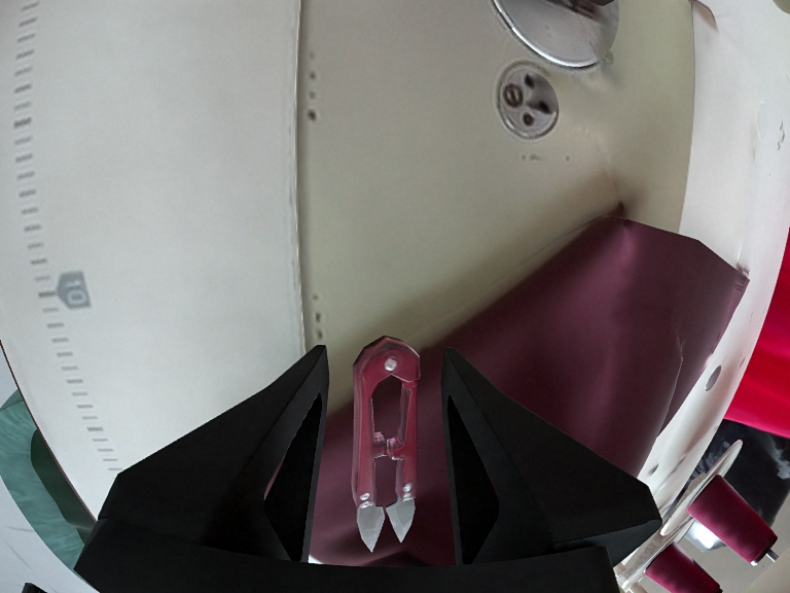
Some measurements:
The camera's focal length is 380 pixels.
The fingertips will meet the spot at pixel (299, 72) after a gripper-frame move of 2 centimetres left, 8 centimetres up and 1 centimetre forward.
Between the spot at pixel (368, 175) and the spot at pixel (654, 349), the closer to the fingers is the spot at pixel (368, 175).
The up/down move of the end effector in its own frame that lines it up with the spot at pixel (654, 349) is 2 centimetres down.
